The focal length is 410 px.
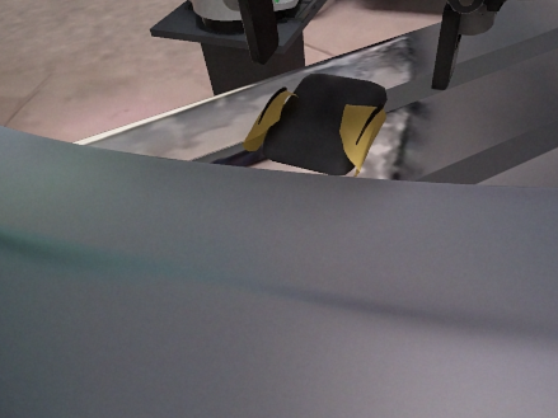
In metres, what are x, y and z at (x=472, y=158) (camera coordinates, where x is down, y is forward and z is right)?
(-0.026, 0.208, 0.099)

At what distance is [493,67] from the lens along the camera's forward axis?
27.8cm

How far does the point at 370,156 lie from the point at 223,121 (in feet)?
0.30

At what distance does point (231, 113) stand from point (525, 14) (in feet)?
0.76

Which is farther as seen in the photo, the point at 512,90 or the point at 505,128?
the point at 512,90

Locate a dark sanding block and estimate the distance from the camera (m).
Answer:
(336,140), 0.204 m

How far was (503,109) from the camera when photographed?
0.744 ft

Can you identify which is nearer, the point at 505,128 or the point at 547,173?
the point at 547,173

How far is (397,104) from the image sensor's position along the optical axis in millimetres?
263

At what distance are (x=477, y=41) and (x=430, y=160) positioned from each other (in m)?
0.13

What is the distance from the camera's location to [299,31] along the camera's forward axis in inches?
24.08

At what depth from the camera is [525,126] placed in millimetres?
216

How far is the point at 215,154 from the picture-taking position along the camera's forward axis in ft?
0.76

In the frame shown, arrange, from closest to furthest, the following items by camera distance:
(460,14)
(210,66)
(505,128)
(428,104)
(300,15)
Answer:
(460,14) → (505,128) → (428,104) → (300,15) → (210,66)

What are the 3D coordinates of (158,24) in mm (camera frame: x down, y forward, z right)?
(-295, 660, -192)

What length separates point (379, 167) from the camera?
0.21 meters

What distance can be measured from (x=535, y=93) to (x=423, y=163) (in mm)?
92

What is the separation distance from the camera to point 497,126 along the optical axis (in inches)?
8.60
